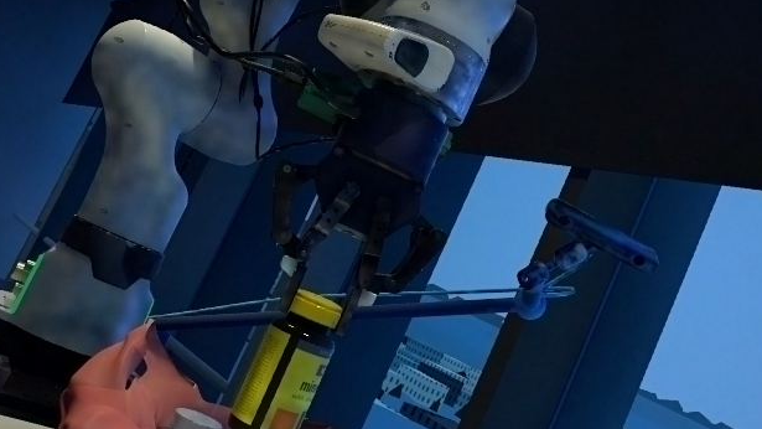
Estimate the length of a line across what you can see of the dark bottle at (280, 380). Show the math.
Real span ≈ 4.9 cm
Opposite edges: (250, 367), (313, 395)
Span in pixels = sqrt((313 - 250)^2 + (395 - 367)^2) = 69 px
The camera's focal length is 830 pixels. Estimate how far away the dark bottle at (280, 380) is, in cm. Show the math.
Distance from the camera = focal length * real span / span in pixels = 830 * 4.9 / 69 = 58.9 cm
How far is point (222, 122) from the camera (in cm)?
104.4
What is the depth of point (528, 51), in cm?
72.3
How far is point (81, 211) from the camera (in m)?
1.001
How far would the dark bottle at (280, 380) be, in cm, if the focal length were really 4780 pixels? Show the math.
Distance from the camera = focal length * real span / span in pixels = 4780 * 4.9 / 69 = 339.4 cm
